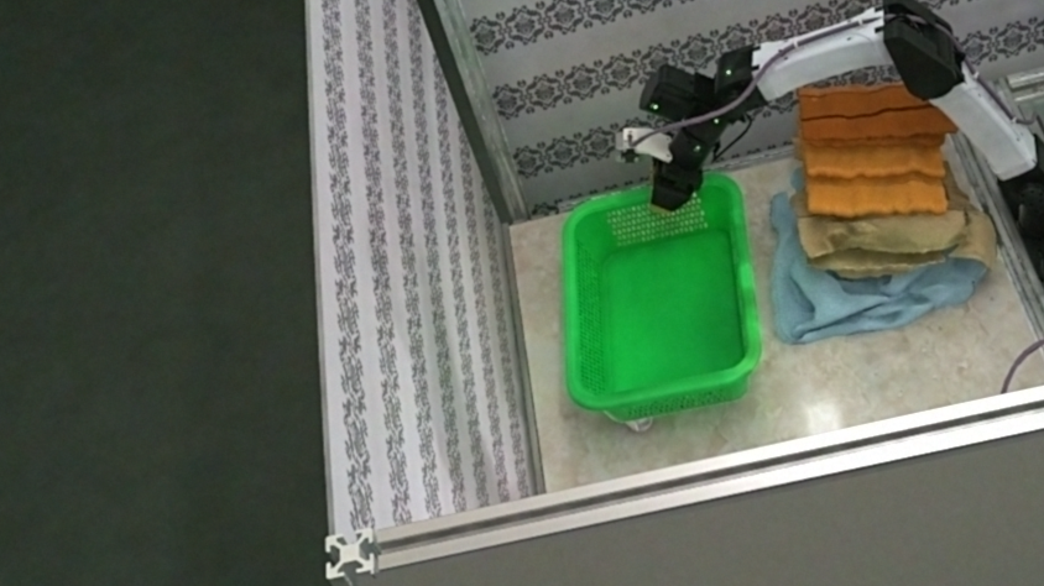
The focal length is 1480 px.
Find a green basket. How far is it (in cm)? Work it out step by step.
Position in the image: (678, 291)
Opposite edges: (564, 310), (754, 286)
Size in pixels = √((754 - 564)² + (310 - 286)²) = 192 px
True size ≈ 26.9 cm
Distance from the camera = focal length × true size / size in pixels = 1480 × 26.9 / 192 = 207.4 cm
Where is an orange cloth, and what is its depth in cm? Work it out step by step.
Position in the image: (891, 168)
Opposite edges: (801, 150), (939, 148)
Size in pixels = √((939 - 801)² + (150 - 148)²) = 138 px
True size ≈ 19.5 cm
Distance from the camera = focal length × true size / size in pixels = 1480 × 19.5 / 138 = 209.1 cm
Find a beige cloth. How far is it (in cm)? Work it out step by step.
Position in the image: (887, 249)
Opposite edges: (801, 247), (984, 213)
Size in pixels = √((984 - 801)² + (247 - 213)²) = 186 px
True size ≈ 26.2 cm
Distance from the camera = focal length × true size / size in pixels = 1480 × 26.2 / 186 = 208.5 cm
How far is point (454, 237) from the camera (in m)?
1.95
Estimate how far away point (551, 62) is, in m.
2.23
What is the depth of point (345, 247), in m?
1.22
